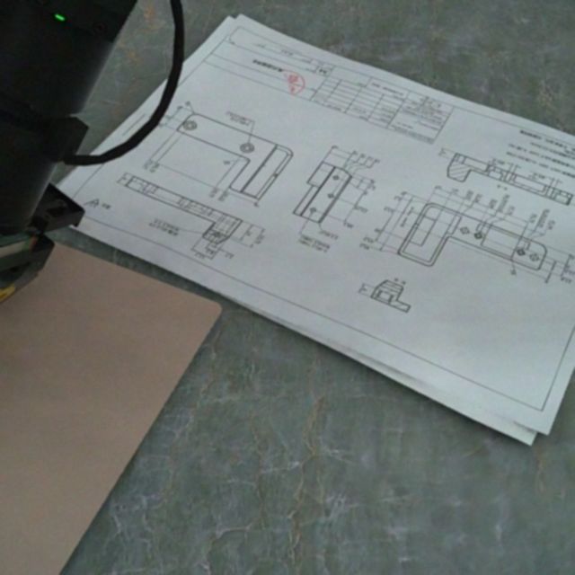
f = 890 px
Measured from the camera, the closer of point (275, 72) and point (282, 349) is point (282, 349).
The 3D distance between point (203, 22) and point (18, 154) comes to 0.30 m.
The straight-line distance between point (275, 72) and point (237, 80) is 0.03 m.
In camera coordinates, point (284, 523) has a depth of 0.39 m.
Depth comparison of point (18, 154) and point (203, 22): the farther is point (203, 22).
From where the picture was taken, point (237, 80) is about 0.58 m away.
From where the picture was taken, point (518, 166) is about 0.54 m away.
